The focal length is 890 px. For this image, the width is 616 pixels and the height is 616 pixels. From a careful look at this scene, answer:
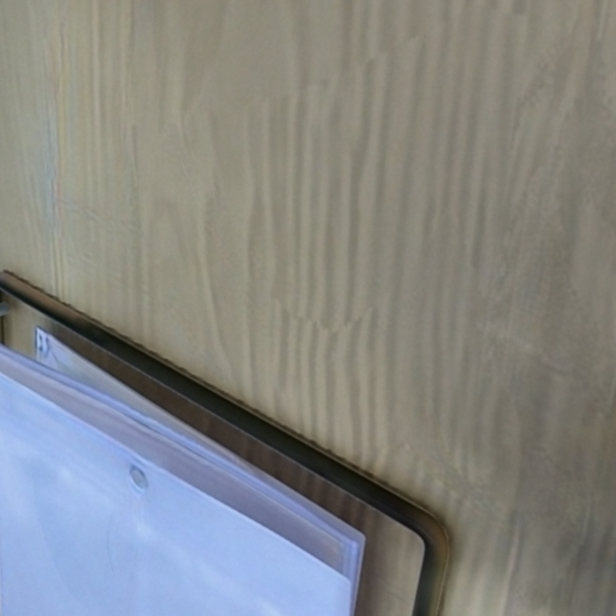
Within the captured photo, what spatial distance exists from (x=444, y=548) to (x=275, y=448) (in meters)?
0.058

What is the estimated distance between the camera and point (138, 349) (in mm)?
299

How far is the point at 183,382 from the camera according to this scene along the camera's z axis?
0.929ft

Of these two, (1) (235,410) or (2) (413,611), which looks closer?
(2) (413,611)

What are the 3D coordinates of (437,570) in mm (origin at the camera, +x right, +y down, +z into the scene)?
(33, 68, 232)

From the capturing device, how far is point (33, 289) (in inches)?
13.23

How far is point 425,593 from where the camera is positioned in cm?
23.5

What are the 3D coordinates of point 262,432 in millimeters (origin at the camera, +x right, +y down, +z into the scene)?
(-14, 37, 263)

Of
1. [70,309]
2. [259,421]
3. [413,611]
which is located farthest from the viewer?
[70,309]

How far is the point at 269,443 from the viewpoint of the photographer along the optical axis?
26.1 cm

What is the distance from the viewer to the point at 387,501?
0.237m

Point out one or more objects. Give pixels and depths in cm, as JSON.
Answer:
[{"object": "black wire storage rack", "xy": [282, 444], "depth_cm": 25.8}]

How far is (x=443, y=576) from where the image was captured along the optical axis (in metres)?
0.234

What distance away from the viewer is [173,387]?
285 millimetres

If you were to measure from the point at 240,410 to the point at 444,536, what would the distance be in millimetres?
74

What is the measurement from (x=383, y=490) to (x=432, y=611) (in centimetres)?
3.4
